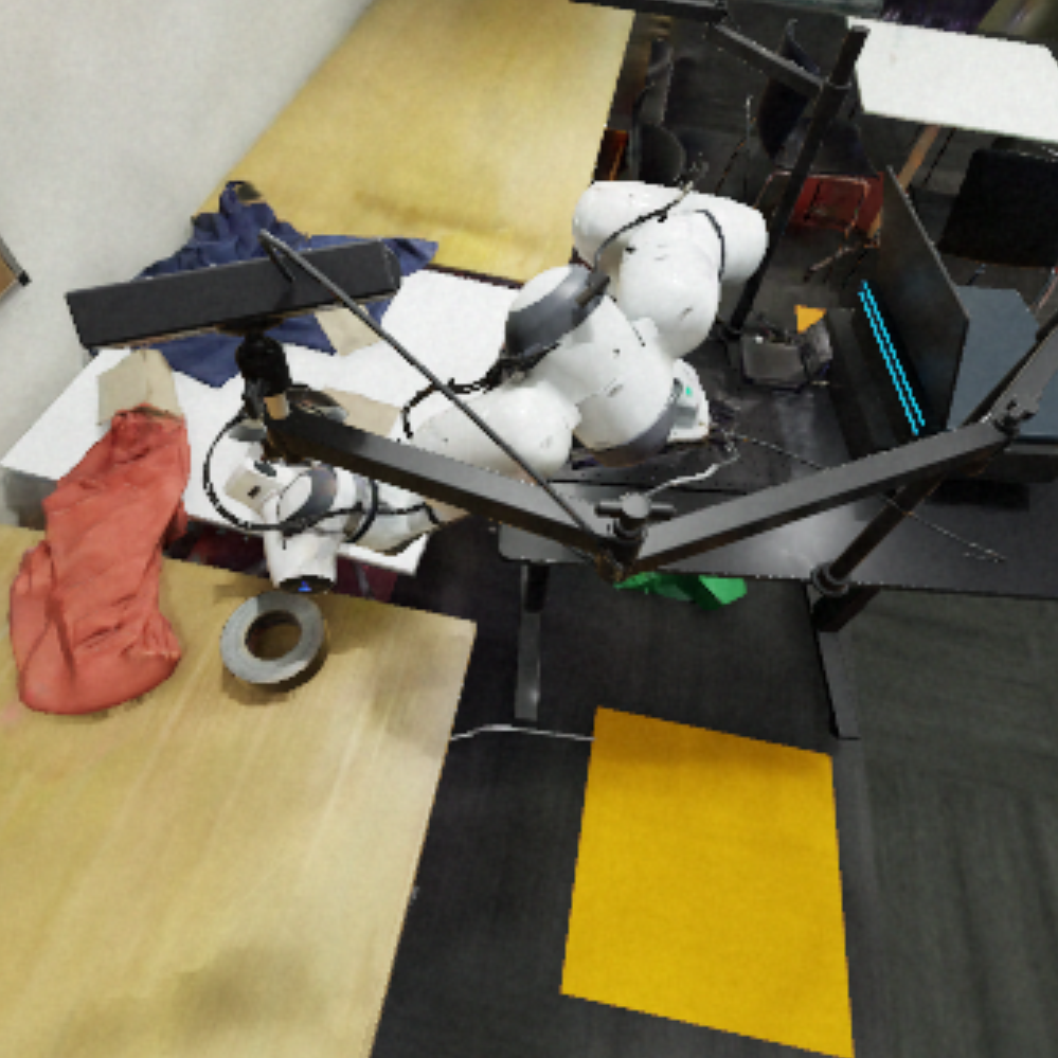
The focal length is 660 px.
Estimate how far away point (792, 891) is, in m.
1.51
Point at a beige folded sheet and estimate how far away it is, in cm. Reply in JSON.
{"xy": [144, 373], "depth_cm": 124.0}
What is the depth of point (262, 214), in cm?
156.0
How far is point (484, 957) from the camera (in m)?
1.40
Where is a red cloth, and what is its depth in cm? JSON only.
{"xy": [81, 579], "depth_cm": 96.9}
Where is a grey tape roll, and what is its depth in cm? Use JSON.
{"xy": [274, 681], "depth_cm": 92.4}
